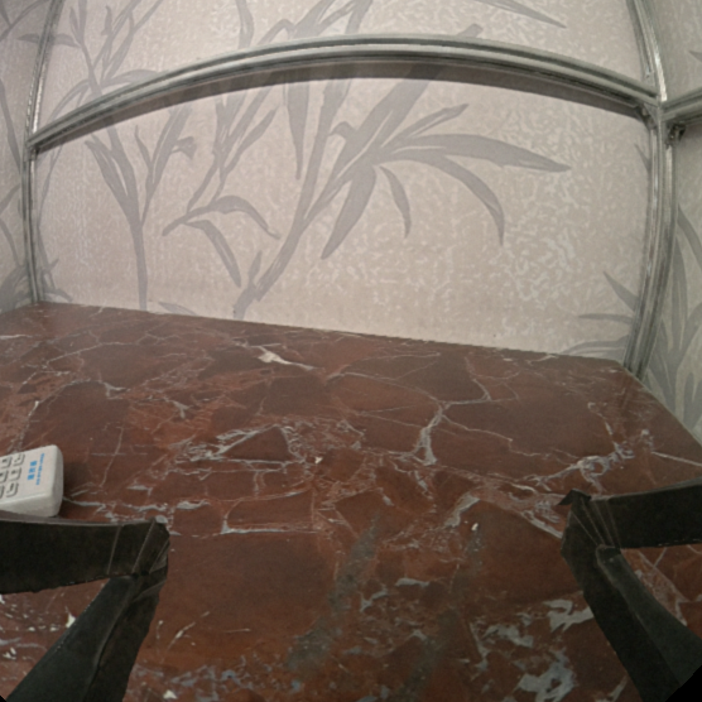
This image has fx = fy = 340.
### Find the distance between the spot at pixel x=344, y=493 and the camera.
Roughly 181 mm.

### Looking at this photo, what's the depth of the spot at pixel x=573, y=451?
Roughly 210 mm.

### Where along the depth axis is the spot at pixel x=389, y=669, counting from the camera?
Roughly 88 mm.

